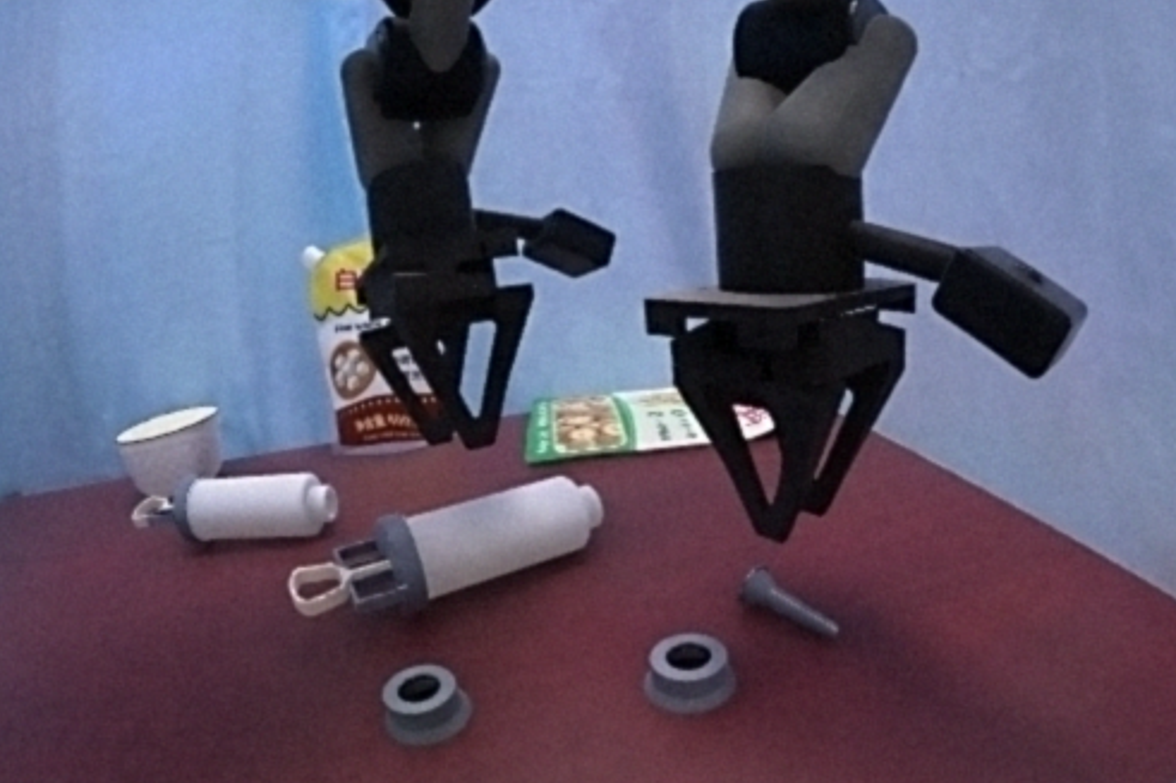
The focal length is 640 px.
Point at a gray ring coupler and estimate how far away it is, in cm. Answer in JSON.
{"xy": [667, 683], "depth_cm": 23.5}
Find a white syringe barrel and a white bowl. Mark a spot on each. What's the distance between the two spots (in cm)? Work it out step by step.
White syringe barrel: pixel (489, 542), depth ≈ 31.7 cm
White bowl: pixel (176, 444), depth ≈ 46.3 cm
Gap across the image ≈ 35.6 cm
Depth gap = 46.3 − 31.7 = 14.6 cm
Distance = √(gap across the image² + depth gap²) = √(35.6² + 14.6²) = 38.5 cm
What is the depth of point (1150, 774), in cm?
15.9
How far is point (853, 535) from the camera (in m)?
0.361
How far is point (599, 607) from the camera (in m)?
0.311
